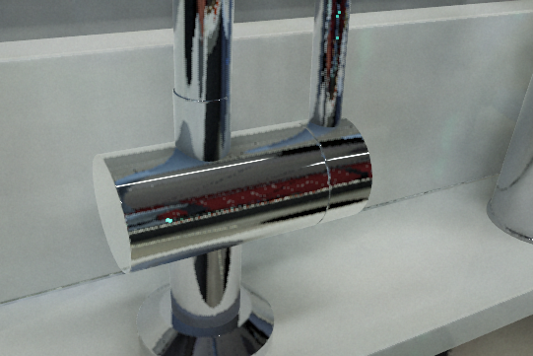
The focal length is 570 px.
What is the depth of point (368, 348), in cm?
23.3
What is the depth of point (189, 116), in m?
0.173
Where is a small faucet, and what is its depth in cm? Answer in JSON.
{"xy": [175, 324], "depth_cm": 21.7}
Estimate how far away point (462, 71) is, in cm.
29.9
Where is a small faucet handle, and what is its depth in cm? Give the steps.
Location: (323, 96)
Edges: (311, 62), (345, 64)
Span in pixels = √((345 − 311)² + (64 − 62)²) = 34 px
Real span ≈ 1.2 cm
Depth = focal length × real span / span in pixels = 570 × 1.2 / 34 = 20.1 cm
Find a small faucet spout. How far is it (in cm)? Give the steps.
Location: (209, 51)
Edges: (174, 80), (231, 80)
Span in pixels = 231 − 174 = 57 px
Real span ≈ 1.7 cm
Depth = focal length × real span / span in pixels = 570 × 1.7 / 57 = 17.0 cm
